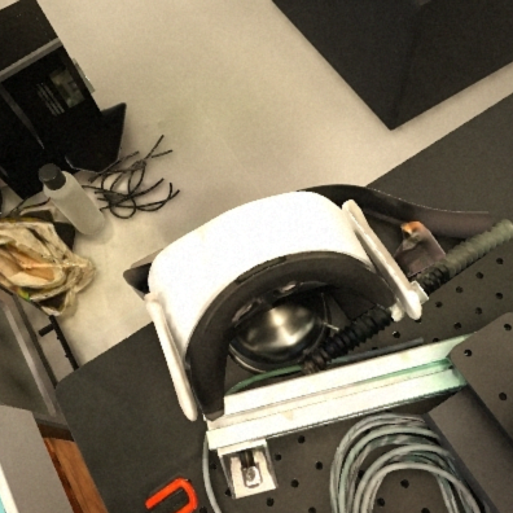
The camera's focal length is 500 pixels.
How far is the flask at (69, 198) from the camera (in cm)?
121.0
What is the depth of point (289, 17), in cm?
159.1
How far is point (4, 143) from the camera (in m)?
1.28
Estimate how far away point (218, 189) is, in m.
1.39
